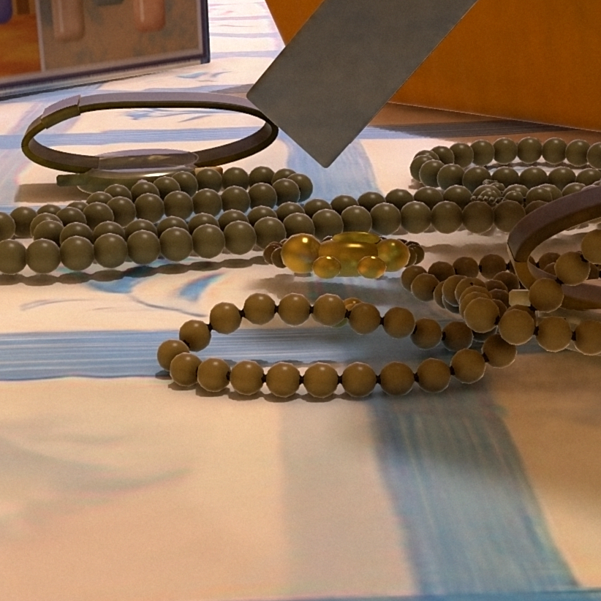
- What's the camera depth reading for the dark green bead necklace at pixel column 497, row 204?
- The estimated depth of the dark green bead necklace at pixel column 497, row 204 from the camera is 35.4 centimetres.
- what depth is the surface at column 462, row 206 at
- The surface at column 462, row 206 appears at a camera distance of 36.0 centimetres.
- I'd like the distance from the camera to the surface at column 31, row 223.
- The depth of the surface at column 31, row 223 is 34.3 centimetres.
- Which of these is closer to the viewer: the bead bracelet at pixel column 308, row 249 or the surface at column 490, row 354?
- For the bead bracelet at pixel column 308, row 249 versus the surface at column 490, row 354, closer to the camera is the surface at column 490, row 354.
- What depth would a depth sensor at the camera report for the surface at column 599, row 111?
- The surface at column 599, row 111 lies at roughly 46.9 centimetres from the camera.
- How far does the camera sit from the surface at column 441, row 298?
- The z-distance from the camera to the surface at column 441, row 298 is 28.2 centimetres.
